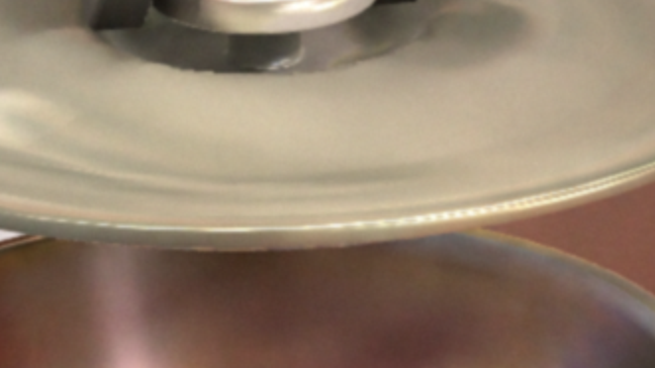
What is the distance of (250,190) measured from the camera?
18.42 inches

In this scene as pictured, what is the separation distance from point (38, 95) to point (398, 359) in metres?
0.127

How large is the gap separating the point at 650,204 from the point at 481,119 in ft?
3.806

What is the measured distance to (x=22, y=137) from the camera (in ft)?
1.590

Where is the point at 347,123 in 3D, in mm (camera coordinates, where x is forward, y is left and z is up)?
(484, -2, 7)

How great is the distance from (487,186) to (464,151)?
1.3 cm

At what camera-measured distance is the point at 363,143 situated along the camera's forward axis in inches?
18.88

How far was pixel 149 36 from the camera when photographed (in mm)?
525

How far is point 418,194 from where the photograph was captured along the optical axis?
0.465 metres

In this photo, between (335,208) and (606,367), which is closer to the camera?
(335,208)

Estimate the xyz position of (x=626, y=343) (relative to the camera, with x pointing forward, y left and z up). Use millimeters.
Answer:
(579, -44, -23)

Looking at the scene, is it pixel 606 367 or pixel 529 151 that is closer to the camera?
pixel 529 151

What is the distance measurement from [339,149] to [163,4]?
43mm

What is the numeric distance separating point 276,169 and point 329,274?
138 millimetres

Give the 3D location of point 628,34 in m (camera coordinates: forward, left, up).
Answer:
(0.515, -0.039, 0.019)

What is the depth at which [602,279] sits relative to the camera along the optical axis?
0.587m

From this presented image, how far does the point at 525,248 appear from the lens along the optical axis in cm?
59.9

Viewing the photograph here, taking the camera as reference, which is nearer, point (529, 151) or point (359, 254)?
point (529, 151)

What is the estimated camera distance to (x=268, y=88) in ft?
1.615

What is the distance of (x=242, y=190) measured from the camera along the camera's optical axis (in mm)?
468

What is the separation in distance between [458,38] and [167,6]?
3.8cm
